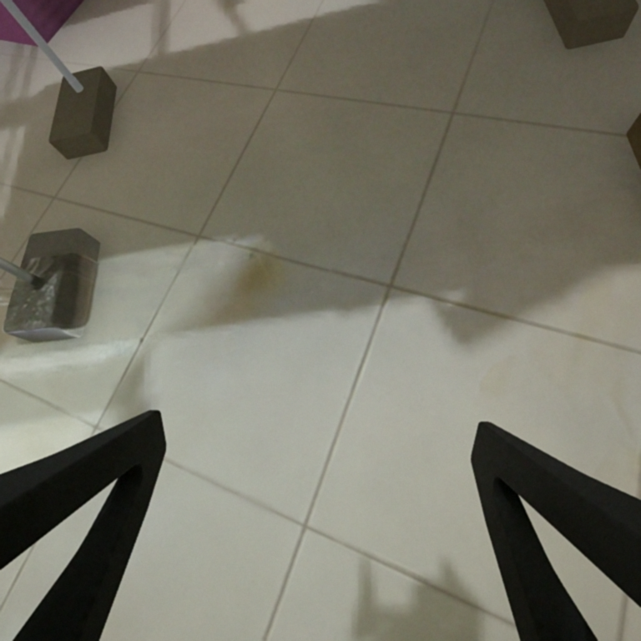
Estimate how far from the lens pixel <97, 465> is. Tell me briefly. About 3.2 inches from the camera.
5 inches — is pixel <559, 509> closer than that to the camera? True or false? true
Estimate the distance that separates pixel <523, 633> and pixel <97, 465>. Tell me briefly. It's about 3.8 inches.
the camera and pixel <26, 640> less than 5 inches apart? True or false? true
